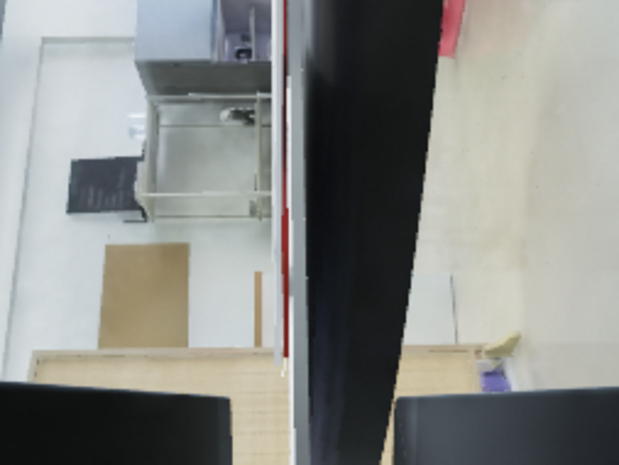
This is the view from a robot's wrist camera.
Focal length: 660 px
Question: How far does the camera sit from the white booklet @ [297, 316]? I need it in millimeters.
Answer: 91

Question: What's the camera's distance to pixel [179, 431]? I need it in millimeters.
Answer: 54

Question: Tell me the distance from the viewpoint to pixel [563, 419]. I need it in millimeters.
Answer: 39

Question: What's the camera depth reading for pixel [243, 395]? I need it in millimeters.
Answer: 2005

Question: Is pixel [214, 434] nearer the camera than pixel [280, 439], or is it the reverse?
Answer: pixel [214, 434]

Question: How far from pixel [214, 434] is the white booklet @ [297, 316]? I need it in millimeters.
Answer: 25

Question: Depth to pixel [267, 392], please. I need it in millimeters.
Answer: 2012

